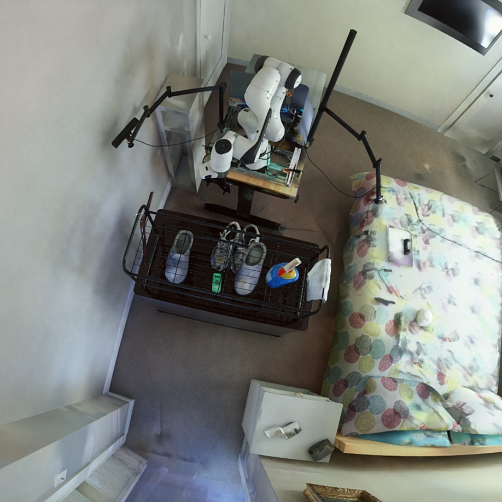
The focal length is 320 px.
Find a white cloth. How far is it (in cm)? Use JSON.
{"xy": [323, 269], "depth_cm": 126.2}
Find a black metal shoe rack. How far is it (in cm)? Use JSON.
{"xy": [308, 314], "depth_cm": 135.2}
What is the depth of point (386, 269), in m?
2.096
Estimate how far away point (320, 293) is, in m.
1.234
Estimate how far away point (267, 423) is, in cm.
154.1
